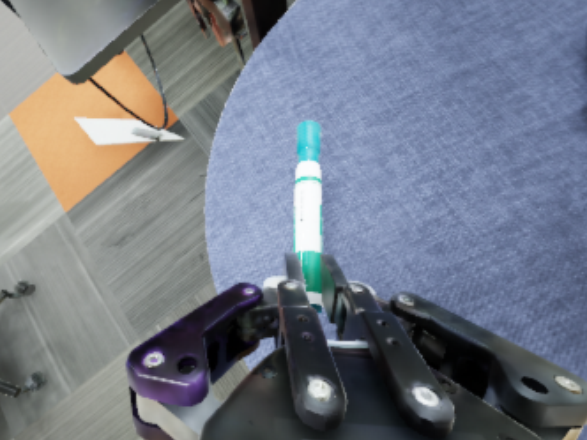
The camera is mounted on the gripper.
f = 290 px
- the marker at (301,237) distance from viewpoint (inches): 6.8
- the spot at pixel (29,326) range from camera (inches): 39.3
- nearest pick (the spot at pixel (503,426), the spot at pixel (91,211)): spot at pixel (503,426)
